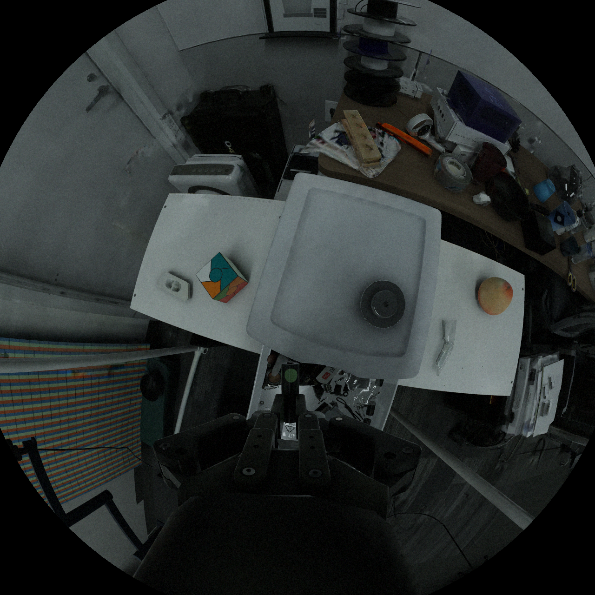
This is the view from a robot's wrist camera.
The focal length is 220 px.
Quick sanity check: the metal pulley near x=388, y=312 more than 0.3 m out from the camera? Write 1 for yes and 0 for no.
0
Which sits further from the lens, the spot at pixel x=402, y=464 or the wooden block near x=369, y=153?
wooden block near x=369, y=153
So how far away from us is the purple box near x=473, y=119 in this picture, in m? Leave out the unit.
0.316
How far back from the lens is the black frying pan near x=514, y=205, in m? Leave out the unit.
0.443
